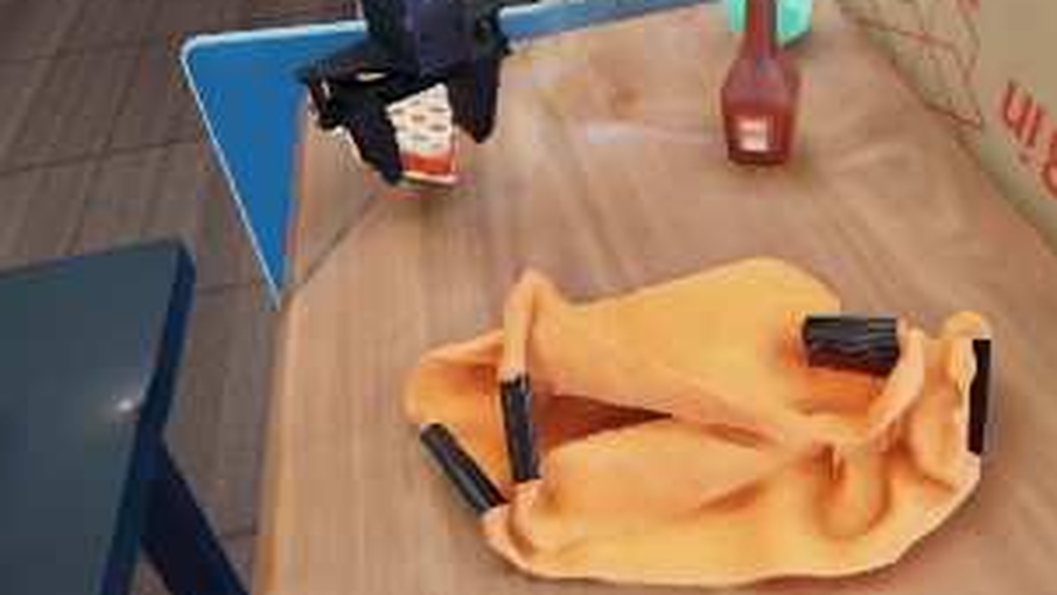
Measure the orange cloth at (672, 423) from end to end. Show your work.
True size ≈ 20.4 cm
Edge pixels: (417, 423), (986, 423)
Apparent size = 986 - 417 = 569 px
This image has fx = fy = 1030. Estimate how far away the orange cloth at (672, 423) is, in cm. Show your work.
Depth = focal length × true size / apparent size = 1030 × 20.4 / 569 = 36.9 cm
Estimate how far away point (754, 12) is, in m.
0.47
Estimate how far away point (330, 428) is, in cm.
40.3
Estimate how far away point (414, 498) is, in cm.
37.3
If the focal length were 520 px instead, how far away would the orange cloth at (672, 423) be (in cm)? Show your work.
Depth = focal length × true size / apparent size = 520 × 20.4 / 569 = 18.6 cm
